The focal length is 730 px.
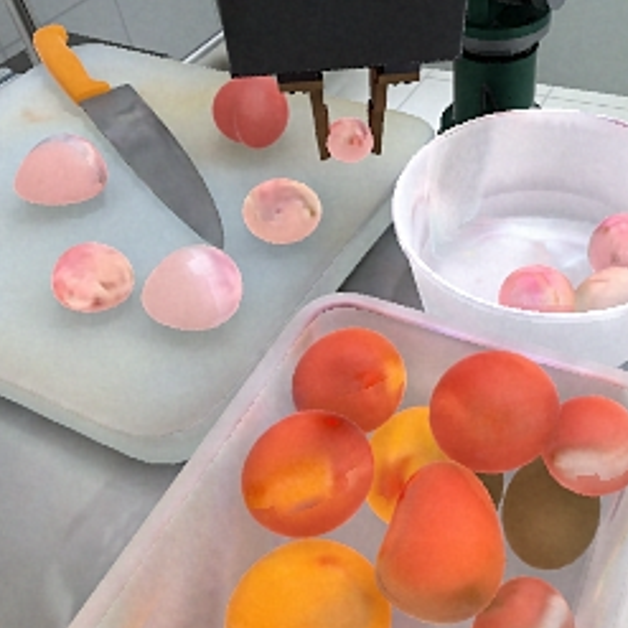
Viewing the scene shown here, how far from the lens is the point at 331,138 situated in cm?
47.9

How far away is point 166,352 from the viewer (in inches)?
17.72

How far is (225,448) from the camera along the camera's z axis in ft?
1.09

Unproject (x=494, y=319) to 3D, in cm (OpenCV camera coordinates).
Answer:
(9.7, 0.3, 38.3)

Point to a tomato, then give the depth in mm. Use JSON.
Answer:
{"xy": [598, 443], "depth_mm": 293}

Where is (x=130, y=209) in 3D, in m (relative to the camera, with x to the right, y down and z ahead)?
(-0.129, -0.076, 0.553)

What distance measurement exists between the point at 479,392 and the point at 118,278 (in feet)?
0.83

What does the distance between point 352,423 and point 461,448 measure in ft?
0.17

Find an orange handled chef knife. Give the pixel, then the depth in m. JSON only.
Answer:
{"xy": [133, 115], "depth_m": 0.627}

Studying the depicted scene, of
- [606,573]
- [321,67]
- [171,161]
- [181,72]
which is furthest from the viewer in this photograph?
[181,72]

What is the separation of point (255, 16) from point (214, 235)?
0.519ft

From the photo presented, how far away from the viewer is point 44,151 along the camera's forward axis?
1.749ft

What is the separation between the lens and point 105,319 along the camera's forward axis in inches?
18.83

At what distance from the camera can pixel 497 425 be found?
0.981ft

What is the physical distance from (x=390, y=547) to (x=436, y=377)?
107mm

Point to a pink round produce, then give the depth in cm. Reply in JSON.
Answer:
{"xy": [57, 156], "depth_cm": 53.1}

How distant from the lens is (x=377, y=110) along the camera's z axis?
1.535 feet

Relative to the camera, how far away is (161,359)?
446 mm

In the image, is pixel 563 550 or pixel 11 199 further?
pixel 11 199

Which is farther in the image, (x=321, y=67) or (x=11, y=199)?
(x=11, y=199)
